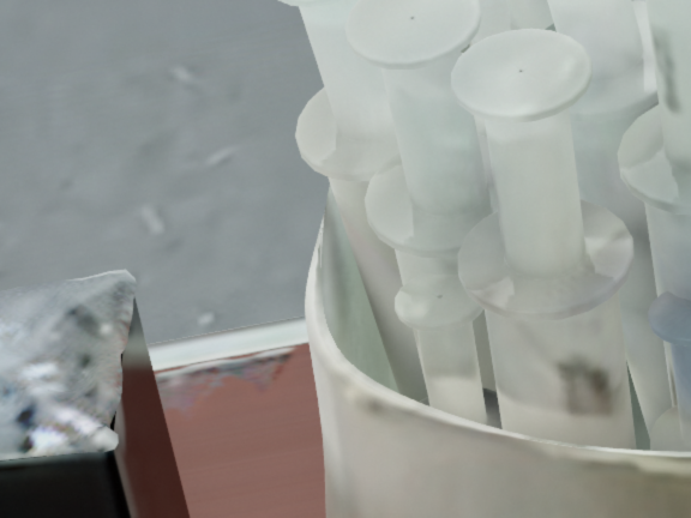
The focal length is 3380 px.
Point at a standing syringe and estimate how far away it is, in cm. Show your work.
Pixel: (548, 290)
Opposite edges: (463, 243), (632, 237)
Span in the image = sqrt((632 - 463)^2 + (243 - 237)^2) = 169 px
Physical span: about 2.4 cm
Depth = focal length * physical span / span in the image = 3380 * 2.4 / 169 = 48.0 cm
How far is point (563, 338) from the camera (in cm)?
48.1
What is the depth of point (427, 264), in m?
0.498
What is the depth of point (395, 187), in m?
0.502
